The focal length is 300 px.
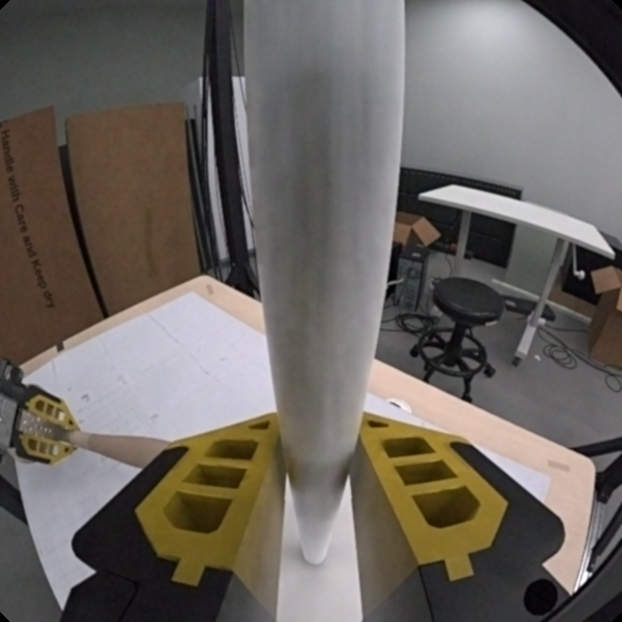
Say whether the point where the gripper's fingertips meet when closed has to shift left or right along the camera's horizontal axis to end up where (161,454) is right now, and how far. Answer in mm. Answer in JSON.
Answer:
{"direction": "left", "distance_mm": 35}

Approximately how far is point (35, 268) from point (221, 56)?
135.1cm

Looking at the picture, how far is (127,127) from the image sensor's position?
49.26 inches

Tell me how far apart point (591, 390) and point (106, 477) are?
6.528 feet

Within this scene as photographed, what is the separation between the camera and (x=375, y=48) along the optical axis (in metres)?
0.020

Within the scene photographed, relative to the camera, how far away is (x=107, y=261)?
1427 millimetres

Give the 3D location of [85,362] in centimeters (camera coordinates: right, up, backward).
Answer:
(-44.2, -10.2, -46.1)

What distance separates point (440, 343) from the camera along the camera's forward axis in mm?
1257

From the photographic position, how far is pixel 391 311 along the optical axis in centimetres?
181.4

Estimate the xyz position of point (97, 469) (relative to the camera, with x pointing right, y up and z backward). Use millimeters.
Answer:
(-283, -211, -285)

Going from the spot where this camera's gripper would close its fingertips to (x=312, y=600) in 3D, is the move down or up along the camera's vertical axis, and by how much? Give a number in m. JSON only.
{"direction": "down", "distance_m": 0.202}

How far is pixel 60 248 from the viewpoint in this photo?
1.070 meters

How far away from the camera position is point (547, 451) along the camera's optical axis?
1.029 feet

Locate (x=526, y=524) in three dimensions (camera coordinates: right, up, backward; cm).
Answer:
(3.3, -3.2, -2.8)

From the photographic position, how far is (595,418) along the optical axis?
3.069 feet

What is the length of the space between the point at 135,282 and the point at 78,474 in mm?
1632

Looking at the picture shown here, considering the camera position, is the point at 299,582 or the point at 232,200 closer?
the point at 299,582

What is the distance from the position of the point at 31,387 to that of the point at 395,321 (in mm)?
1716

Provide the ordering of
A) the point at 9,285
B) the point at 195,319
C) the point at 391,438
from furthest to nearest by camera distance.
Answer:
the point at 9,285
the point at 195,319
the point at 391,438

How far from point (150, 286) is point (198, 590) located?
2.031 metres

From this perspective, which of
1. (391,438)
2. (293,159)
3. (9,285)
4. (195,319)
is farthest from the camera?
(9,285)

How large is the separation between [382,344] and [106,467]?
141.7 cm

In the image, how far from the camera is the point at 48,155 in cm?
85.1

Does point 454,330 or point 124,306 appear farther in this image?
point 124,306

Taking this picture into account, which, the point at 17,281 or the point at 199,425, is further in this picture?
the point at 17,281

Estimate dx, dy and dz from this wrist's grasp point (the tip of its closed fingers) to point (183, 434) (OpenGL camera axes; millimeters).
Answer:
(-174, -131, -263)

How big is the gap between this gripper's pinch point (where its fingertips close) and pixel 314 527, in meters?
0.050
